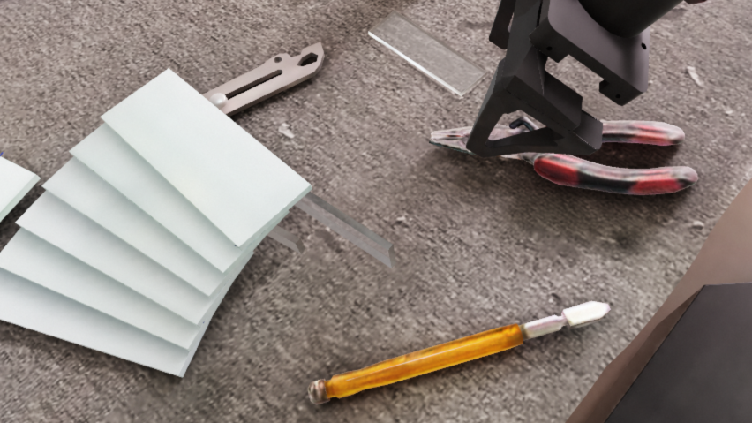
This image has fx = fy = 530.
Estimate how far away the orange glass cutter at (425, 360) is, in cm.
31.2
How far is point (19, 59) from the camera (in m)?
0.438
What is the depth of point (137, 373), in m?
0.321
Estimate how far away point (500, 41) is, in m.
0.364
